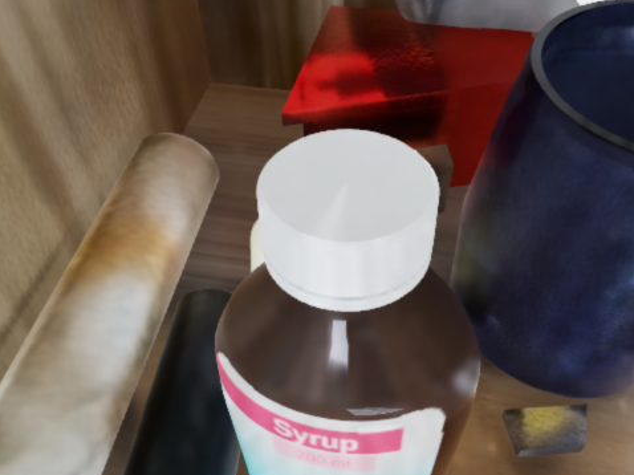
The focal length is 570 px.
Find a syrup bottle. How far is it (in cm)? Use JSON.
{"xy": [360, 439], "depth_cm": 12.2}
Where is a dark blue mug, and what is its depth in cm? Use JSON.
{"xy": [613, 117], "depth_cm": 21.5}
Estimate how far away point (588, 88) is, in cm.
20.6
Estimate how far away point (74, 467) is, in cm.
18.1
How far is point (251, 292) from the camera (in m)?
0.122
